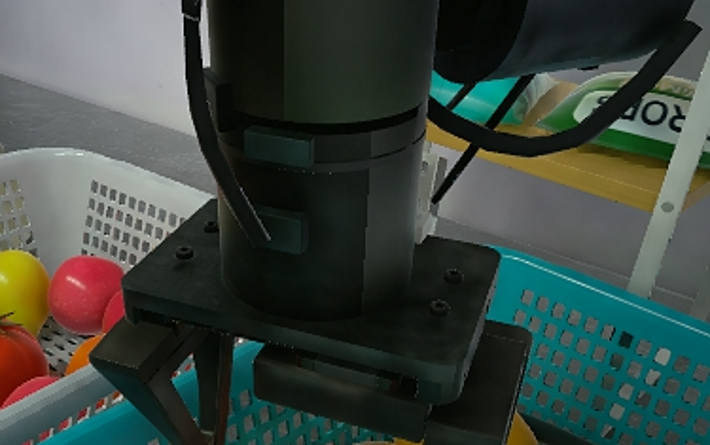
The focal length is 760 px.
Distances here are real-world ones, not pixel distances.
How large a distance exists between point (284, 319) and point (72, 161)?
415 mm

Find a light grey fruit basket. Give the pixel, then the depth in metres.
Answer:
(53, 207), 0.570 metres

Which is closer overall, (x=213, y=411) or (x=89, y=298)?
(x=213, y=411)

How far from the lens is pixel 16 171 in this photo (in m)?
0.549

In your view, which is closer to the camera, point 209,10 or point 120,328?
point 209,10

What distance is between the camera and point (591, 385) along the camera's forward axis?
0.449 m

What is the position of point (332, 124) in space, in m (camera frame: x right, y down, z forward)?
(-0.006, -0.024, 0.187)

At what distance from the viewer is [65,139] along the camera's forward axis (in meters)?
0.914

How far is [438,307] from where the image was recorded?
213 millimetres

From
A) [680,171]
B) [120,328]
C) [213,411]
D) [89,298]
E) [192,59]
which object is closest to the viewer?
[192,59]

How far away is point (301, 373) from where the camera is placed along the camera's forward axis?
20.6cm

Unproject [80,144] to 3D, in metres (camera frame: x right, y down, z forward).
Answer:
(-0.327, -0.092, 0.901)

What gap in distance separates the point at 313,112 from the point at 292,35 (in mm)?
18

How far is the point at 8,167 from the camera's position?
0.544 metres

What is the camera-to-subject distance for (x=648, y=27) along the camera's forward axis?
0.712 feet

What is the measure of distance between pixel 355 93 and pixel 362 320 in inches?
2.50

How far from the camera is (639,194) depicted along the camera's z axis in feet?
1.445

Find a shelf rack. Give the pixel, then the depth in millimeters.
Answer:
(629, 171), 463 millimeters

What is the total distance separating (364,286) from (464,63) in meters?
0.067
